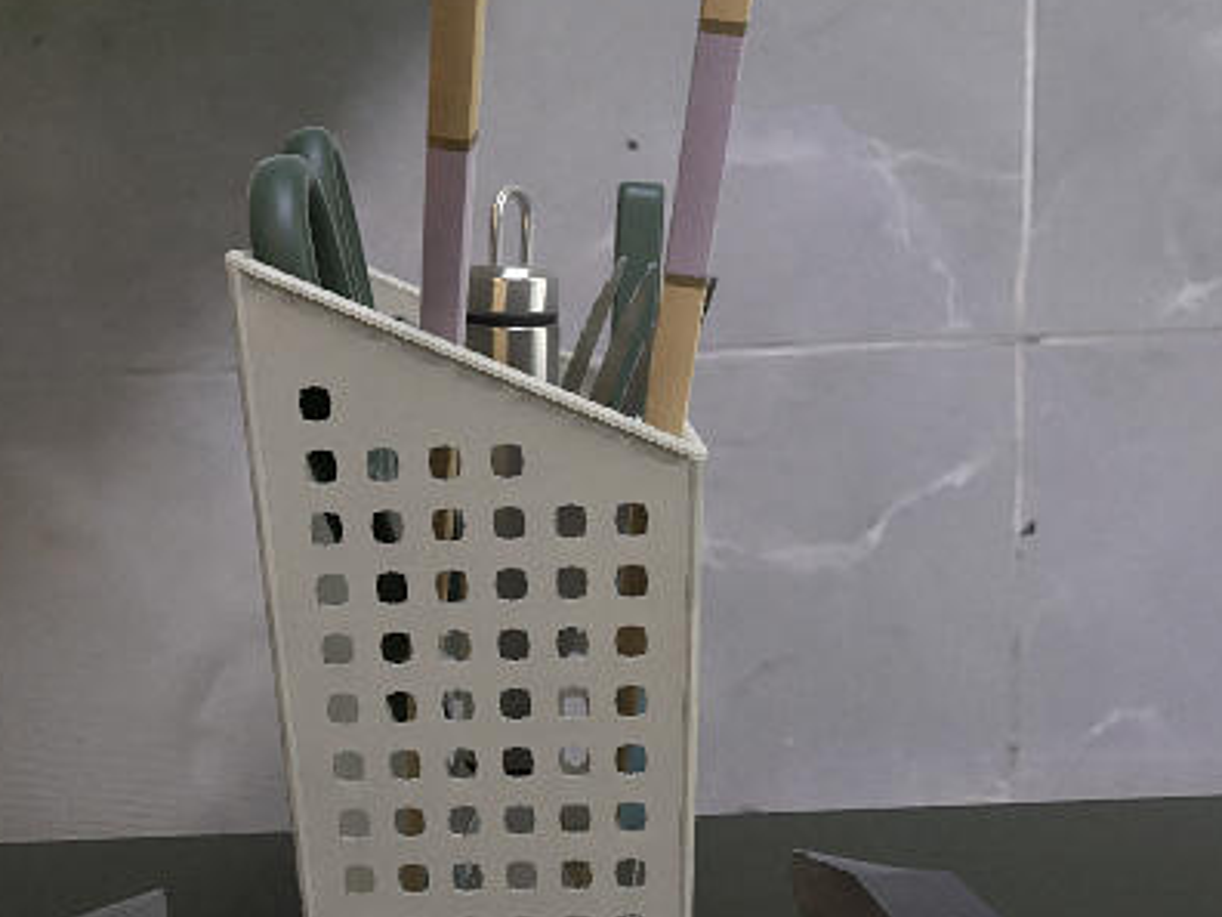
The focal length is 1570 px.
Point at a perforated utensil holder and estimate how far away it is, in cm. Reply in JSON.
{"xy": [288, 338], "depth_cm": 25.0}
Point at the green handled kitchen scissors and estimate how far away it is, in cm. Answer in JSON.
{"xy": [316, 242], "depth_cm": 27.9}
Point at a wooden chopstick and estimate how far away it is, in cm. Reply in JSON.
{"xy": [686, 307], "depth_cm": 24.3}
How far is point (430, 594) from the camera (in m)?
0.26
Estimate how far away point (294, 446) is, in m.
0.25
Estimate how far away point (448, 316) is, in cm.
24.8
